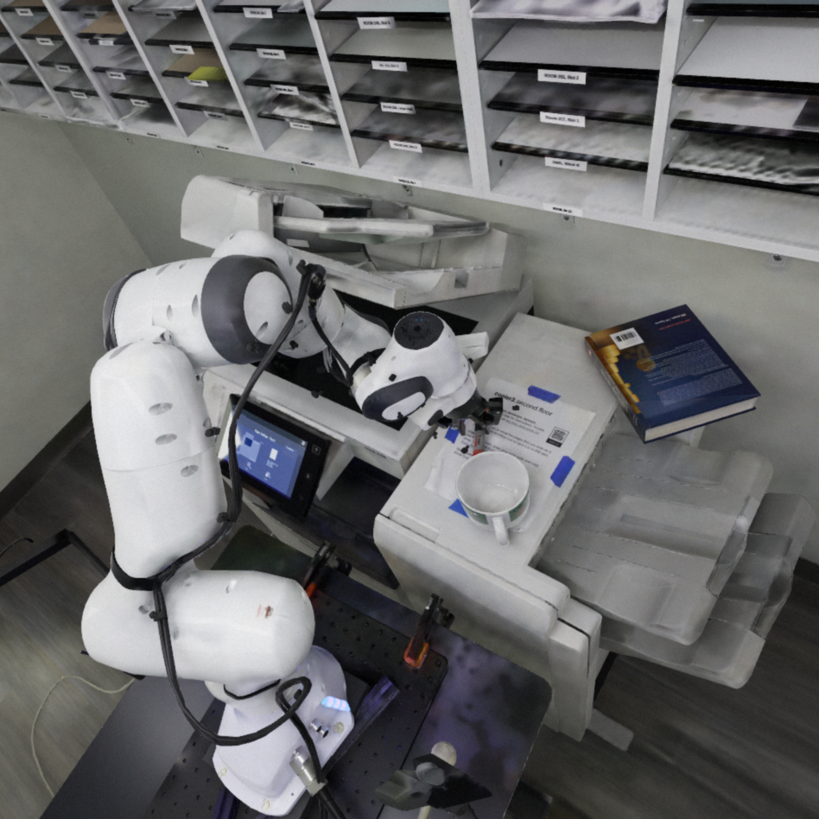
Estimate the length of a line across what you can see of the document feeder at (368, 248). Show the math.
Actual size ≈ 70.9 cm
Opposite edges: (181, 206), (519, 283)
Size in pixels = sqrt((519 - 181)^2 + (283 - 206)^2) = 347 px
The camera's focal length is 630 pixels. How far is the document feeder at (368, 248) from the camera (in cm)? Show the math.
Distance = focal length * actual size / size in pixels = 630 * 70.9 / 347 = 128.7 cm
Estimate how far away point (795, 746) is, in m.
1.588
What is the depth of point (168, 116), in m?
1.484
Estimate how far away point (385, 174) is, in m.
1.100
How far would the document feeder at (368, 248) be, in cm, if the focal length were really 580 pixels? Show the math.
Distance = focal length * actual size / size in pixels = 580 * 70.9 / 347 = 118.5 cm
